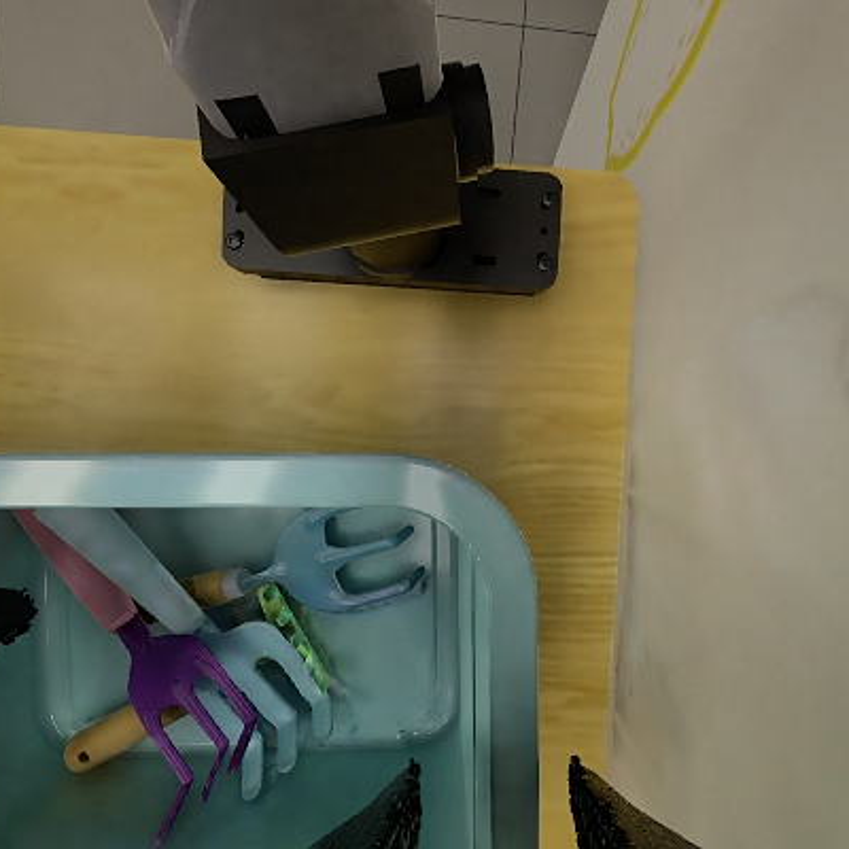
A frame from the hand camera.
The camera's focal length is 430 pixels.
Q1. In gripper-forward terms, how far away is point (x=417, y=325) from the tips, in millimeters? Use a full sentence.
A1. To be level with point (x=417, y=325), the gripper must still advance 146 millimeters.

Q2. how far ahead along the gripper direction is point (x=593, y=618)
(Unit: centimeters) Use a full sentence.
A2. The axial distance from the jaws to point (x=593, y=618) is 16.4 centimeters.

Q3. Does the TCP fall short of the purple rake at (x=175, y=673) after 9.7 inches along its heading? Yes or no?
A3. No.

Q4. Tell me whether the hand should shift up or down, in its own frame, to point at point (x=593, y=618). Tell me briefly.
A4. Move down.

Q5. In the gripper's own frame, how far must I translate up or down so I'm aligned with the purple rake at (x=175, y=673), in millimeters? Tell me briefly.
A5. Move 26 millimeters down.

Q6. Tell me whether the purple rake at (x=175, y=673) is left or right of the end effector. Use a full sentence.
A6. Horizontally, the purple rake at (x=175, y=673) is offset from the gripper to the left.

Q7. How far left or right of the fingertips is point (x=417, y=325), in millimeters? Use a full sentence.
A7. Taken left-right from the claw, point (x=417, y=325) is located 48 millimeters left.

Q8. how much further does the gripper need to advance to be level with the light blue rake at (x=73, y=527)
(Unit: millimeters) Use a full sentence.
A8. Along the gripper's pointing direction, the light blue rake at (x=73, y=527) lies ahead of the fingertips by 85 millimeters.

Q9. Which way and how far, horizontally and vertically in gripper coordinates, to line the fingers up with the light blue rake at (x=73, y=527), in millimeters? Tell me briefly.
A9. Go 214 millimeters left and 62 millimeters up.

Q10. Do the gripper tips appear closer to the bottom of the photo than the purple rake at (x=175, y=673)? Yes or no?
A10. Yes.

